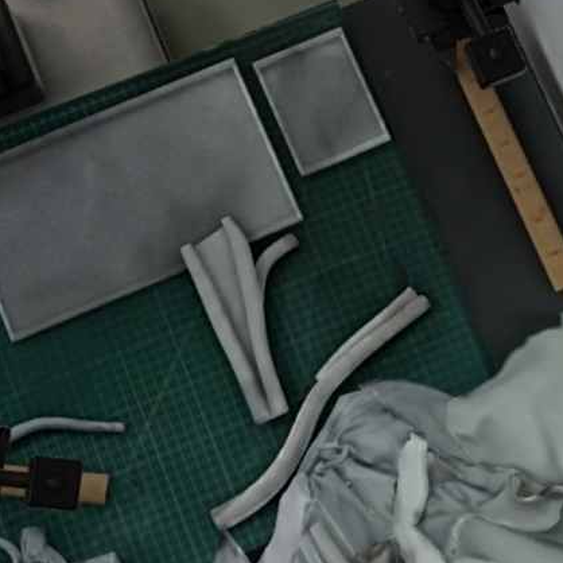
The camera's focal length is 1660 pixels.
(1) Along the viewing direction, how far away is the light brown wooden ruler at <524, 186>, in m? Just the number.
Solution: 1.51
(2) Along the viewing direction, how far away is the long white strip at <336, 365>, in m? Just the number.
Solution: 1.50
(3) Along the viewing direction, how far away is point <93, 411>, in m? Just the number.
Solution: 1.53
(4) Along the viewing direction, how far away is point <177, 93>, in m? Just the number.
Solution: 1.57
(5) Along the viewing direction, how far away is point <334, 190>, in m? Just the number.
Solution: 1.55
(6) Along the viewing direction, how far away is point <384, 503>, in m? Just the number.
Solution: 1.44
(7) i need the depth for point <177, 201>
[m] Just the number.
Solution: 1.55
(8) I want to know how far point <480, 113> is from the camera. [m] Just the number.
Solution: 1.53
